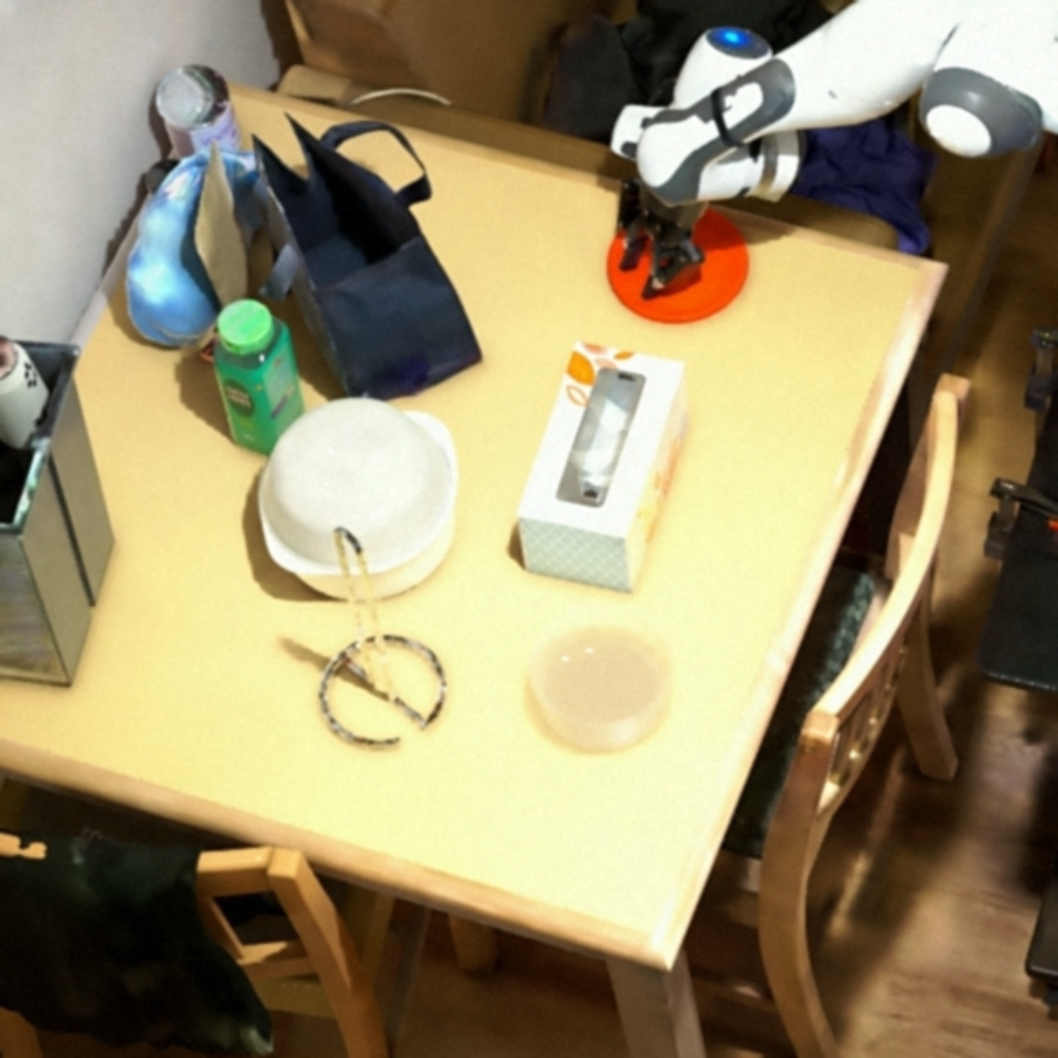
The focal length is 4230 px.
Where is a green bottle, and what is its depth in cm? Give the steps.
Position in the image: (262, 419)
Endpoints: (223, 397), (299, 378)
Size in the image = sqrt((299 - 223)^2 + (397 - 378)^2) = 78 px
Actual size ≈ 8.7 cm
Distance from the camera = focal length * actual size / size in the image = 4230 * 8.7 / 78 = 471.8 cm
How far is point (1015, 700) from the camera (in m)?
5.278
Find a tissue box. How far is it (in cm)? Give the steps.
Position in the image: (586, 438)
Endpoints: (566, 581), (641, 354)
Size in the image = sqrt((641 - 566)^2 + (581 - 354)^2) = 239 px
Actual size ≈ 25.6 cm
Distance from the camera = focal length * actual size / size in the image = 4230 * 25.6 / 239 = 453.1 cm
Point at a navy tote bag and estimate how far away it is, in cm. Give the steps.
Position in the image: (359, 316)
Endpoints: (313, 135), (393, 399)
Size in the image = sqrt((393 - 313)^2 + (399 - 135)^2) = 276 px
Actual size ≈ 30.5 cm
Distance from the camera = focal length * actual size / size in the image = 4230 * 30.5 / 276 = 467.4 cm
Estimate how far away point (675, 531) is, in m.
4.536
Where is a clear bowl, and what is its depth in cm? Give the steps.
Position in the image: (630, 665)
Endpoints: (601, 601), (601, 748)
Size in the image = 748 - 601 = 147 px
Actual size ≈ 15.6 cm
Distance from the camera = focal length * actual size / size in the image = 4230 * 15.6 / 147 = 448.9 cm
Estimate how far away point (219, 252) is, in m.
4.601
